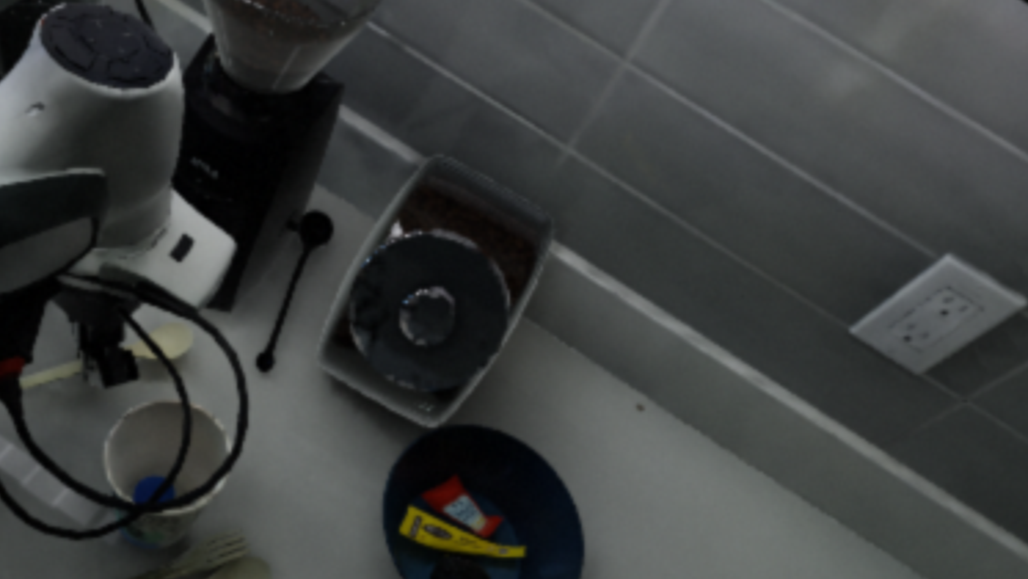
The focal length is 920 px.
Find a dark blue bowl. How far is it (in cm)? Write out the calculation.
Position in the image: (464, 450)
Endpoints: (383, 530), (580, 530)
Size in pixels = 580 - 383 = 197 px
Actual size ≈ 16.6 cm
Depth = focal length · actual size / size in pixels = 920 · 16.6 / 197 = 77.5 cm
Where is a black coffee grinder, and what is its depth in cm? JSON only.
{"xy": [276, 92], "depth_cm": 69.4}
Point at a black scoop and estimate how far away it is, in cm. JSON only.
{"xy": [315, 224], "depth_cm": 93.7}
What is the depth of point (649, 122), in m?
0.757
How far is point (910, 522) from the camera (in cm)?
88.4
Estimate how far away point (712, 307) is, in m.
0.850
